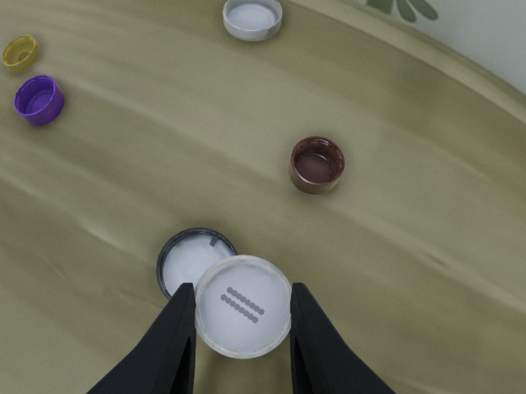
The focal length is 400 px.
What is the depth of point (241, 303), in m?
0.12
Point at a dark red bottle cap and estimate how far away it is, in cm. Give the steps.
Location: (310, 159)
Opposite edges: (302, 191), (328, 139)
Span in the image = sqrt((328 - 302)^2 + (191 - 139)^2) = 58 px
Real span: about 3.3 cm
Depth = focal length * real span / span in the image = 400 * 3.3 / 58 = 22.8 cm
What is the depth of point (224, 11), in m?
0.23
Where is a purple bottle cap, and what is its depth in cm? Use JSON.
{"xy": [39, 102], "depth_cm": 23.4}
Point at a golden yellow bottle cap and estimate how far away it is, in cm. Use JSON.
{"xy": [25, 56], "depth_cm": 24.2}
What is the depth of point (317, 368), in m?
0.08
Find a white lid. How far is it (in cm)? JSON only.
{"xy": [252, 19], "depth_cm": 24.3}
